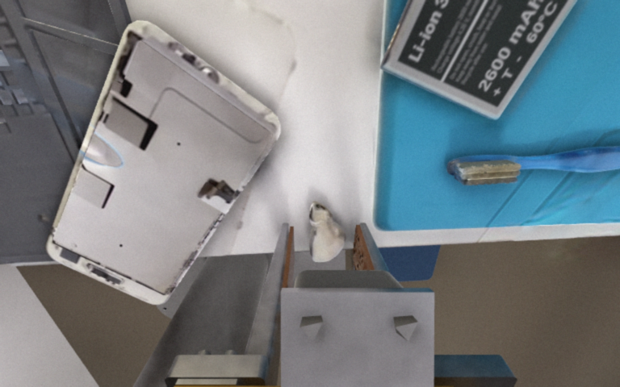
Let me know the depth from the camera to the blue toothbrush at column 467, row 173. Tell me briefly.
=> 12.3 cm.
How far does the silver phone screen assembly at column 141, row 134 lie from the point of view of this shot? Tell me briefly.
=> About 12.6 cm from the camera.
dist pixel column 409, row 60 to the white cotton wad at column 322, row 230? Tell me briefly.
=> About 9.6 cm.
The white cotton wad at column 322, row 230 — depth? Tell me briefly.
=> It's about 15.0 cm away.
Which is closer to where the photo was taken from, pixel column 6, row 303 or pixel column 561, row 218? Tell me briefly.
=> The nearer one is pixel column 561, row 218.
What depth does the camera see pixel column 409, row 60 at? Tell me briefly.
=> Approximately 11.0 cm.
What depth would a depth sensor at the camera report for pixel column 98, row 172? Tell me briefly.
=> The camera is 13.4 cm from pixel column 98, row 172.
